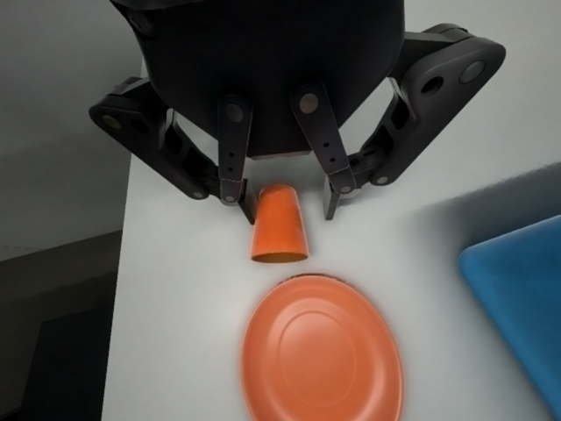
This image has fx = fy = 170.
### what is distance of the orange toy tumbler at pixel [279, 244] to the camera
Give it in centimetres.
Depth: 10.0 centimetres.

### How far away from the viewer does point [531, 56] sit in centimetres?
I'd estimate 18.1 centimetres.

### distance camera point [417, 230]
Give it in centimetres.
I'd estimate 13.2 centimetres.

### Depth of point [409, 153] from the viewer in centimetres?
Roughly 7.5 centimetres from the viewpoint.

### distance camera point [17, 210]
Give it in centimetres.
Looks like 59.5 centimetres.

